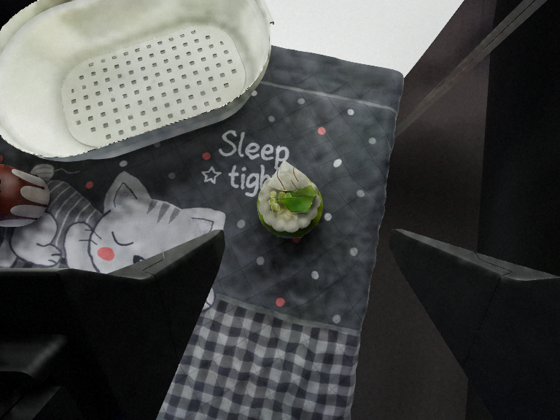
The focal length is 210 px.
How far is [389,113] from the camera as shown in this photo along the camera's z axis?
26.6 centimetres

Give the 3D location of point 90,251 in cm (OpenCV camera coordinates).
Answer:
(-22.0, 4.8, 24.6)

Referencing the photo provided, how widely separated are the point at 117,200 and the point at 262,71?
22.5 cm

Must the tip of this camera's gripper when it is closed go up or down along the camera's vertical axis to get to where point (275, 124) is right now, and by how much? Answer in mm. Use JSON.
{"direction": "up", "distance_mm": 124}

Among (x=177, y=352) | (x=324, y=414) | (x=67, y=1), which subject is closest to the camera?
(x=177, y=352)

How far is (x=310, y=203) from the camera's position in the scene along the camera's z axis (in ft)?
0.617

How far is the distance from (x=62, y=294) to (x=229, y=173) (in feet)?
0.747

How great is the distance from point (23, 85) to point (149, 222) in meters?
0.224

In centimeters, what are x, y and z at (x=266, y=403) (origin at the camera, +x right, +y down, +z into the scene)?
(-1.4, 19.5, 21.3)

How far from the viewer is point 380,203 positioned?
0.252 metres

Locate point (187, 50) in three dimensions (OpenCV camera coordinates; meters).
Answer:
(-0.125, -0.215, 0.286)

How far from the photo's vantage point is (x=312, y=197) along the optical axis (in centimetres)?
18.8

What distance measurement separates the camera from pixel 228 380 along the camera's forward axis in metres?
0.216

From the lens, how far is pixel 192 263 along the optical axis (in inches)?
3.12

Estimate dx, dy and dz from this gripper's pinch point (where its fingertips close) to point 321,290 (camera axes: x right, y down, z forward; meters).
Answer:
(0.032, 0.072, 0.118)

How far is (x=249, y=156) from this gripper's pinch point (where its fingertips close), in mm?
179

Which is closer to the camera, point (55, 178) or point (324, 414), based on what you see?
point (324, 414)

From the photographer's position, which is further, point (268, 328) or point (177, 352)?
point (268, 328)

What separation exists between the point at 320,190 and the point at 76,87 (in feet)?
1.128

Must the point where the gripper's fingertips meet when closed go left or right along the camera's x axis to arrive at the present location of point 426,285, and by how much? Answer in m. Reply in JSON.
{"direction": "right", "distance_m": 0.044}

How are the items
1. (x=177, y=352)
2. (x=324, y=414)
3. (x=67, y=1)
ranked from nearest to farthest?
(x=177, y=352) → (x=324, y=414) → (x=67, y=1)

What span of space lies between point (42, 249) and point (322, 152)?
349 mm

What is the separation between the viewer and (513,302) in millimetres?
55

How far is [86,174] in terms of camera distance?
10.37 inches

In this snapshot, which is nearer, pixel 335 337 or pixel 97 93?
pixel 335 337

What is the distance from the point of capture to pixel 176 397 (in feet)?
0.706

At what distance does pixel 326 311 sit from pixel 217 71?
0.323 metres
